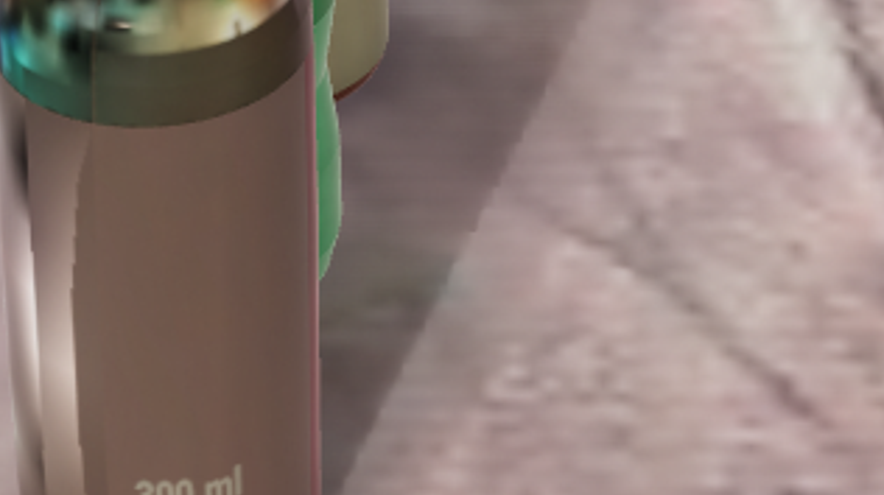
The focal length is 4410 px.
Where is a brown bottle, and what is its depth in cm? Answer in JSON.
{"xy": [146, 250], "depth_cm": 87.7}
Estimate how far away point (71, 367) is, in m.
0.901
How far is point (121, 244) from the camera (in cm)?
87.7
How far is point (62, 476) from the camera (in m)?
0.922
